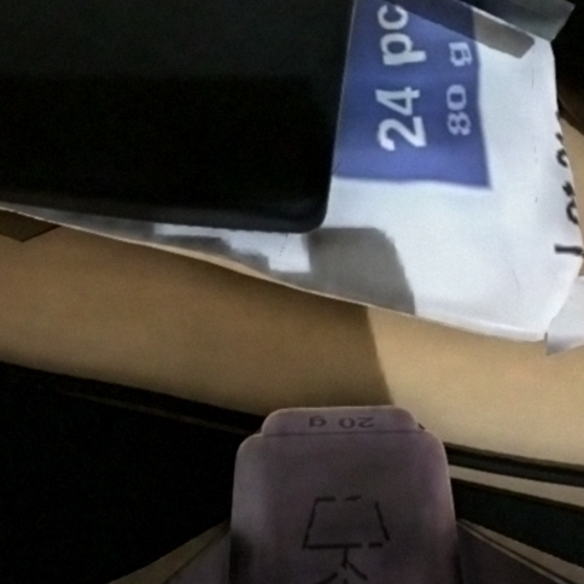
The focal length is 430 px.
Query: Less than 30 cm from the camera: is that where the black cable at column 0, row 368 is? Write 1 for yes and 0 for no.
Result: 1
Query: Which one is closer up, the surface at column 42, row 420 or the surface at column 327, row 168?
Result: The surface at column 327, row 168.
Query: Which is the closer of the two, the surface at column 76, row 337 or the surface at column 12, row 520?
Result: The surface at column 12, row 520.
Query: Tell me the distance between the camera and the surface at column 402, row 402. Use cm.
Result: 12.0 cm.
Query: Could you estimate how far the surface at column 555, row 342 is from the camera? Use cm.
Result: 9.8 cm.
